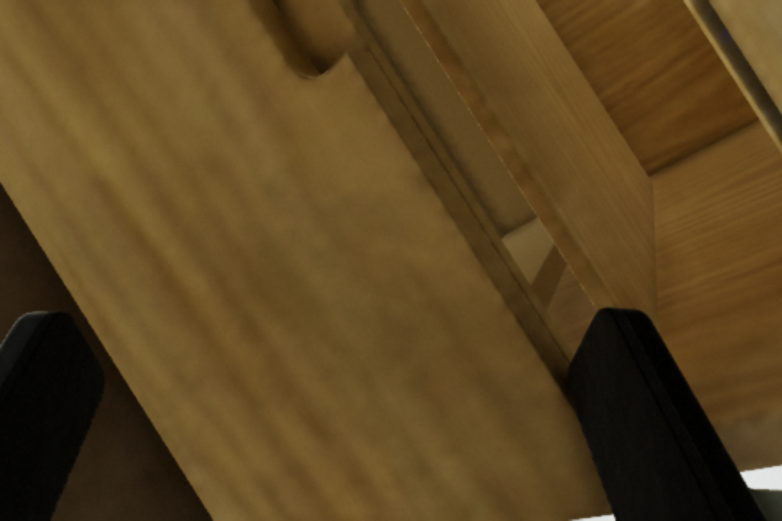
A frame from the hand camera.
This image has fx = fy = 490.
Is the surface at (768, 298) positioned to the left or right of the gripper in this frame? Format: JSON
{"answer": "right"}
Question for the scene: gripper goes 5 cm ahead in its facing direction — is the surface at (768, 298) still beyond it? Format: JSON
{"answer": false}
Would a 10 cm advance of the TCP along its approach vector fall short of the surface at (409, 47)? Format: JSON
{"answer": true}
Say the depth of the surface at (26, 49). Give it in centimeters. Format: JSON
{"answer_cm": 13.1}
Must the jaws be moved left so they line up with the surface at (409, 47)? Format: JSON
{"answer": false}
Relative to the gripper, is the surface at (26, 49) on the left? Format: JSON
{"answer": true}
